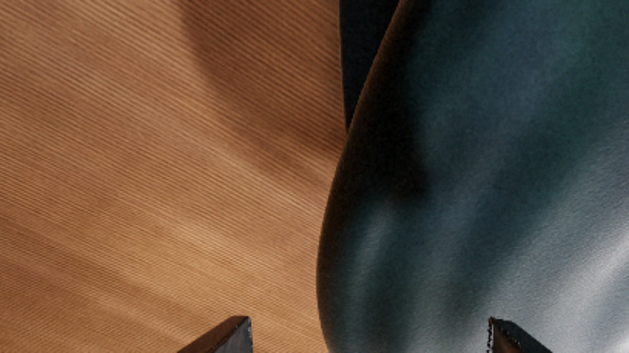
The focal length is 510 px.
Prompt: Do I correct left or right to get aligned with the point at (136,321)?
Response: Left.

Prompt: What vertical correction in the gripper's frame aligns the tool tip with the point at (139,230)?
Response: 47 millimetres down.

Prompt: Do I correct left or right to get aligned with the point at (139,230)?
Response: Left.

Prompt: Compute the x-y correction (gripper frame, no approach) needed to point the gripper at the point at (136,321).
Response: 135 millimetres left, 111 millimetres down.

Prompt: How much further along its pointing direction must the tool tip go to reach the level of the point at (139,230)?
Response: 140 millimetres.

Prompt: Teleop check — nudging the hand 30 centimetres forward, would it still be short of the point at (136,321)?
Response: No.

